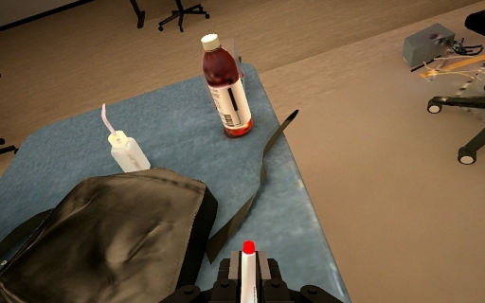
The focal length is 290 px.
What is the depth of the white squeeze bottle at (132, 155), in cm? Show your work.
True size ≈ 5.1 cm
Edge pixels: (119, 164), (141, 150)
Size in the image = sqrt((141 - 119)^2 + (164 - 150)^2) = 26 px
Distance = focal length * true size / size in the image = 290 * 5.1 / 26 = 56.9 cm
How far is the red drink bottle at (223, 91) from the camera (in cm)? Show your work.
True size ≈ 6.3 cm
Edge pixels: (212, 95), (242, 85)
Size in the image = sqrt((242 - 212)^2 + (95 - 85)^2) = 32 px
Distance = focal length * true size / size in the image = 290 * 6.3 / 32 = 57.1 cm
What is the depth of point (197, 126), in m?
0.706
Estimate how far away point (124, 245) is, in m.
0.426
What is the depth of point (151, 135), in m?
0.724
